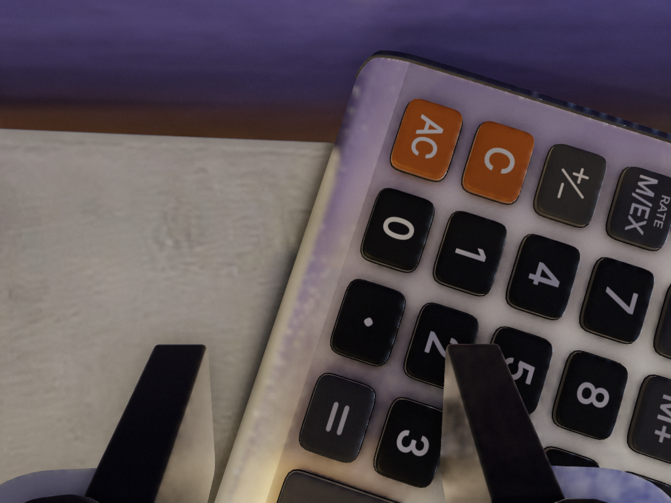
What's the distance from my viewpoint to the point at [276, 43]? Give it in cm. around 16.5 cm
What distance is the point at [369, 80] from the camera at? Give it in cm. around 15.2 cm
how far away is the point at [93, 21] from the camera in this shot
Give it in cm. around 15.3 cm
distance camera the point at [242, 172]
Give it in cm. around 15.7 cm
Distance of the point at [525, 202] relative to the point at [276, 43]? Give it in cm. around 6.1 cm
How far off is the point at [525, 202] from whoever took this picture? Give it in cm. around 14.6 cm
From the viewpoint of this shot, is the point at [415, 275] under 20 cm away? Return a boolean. true
